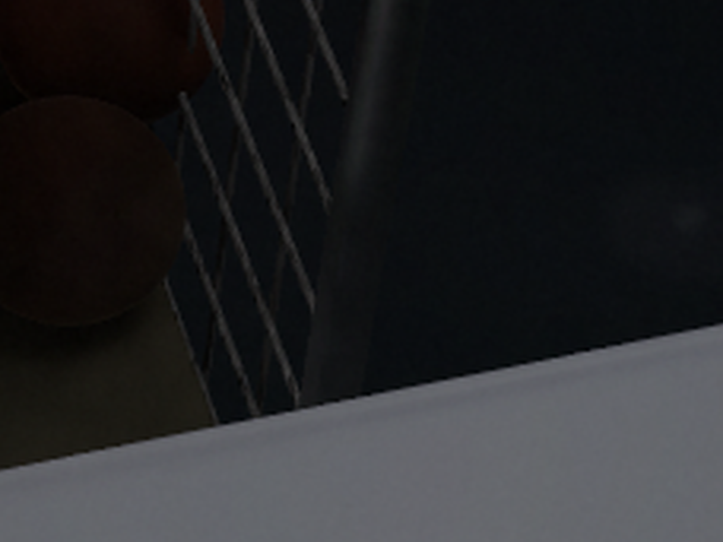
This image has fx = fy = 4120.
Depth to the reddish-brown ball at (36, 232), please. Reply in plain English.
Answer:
Roughly 1.31 meters from the viewpoint.
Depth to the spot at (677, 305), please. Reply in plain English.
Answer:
Roughly 1.97 meters from the viewpoint.
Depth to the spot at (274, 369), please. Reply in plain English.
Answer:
Roughly 1.92 meters from the viewpoint.
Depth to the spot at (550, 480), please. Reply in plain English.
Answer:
Roughly 0.94 meters from the viewpoint.
